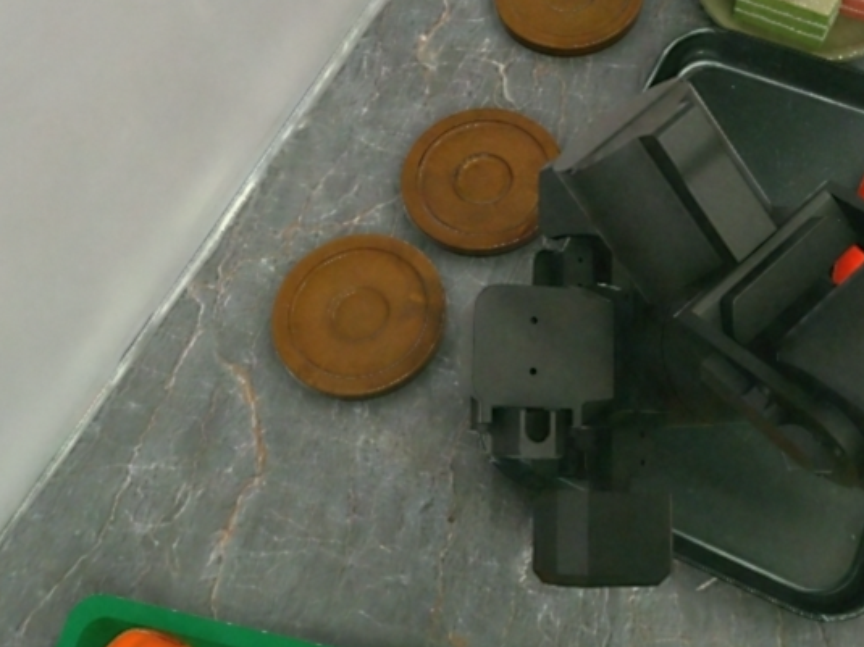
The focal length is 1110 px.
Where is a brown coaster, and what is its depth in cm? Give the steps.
Location: (369, 334)
Endpoints: (271, 317), (448, 317)
Size in the image = 448 − 271 = 177 px
Real size ≈ 11.2 cm
Depth = focal length × real size ÷ size in the image = 1110 × 11.2 ÷ 177 = 70.2 cm
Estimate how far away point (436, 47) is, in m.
0.805
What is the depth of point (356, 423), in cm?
67.0
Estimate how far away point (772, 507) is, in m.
0.619
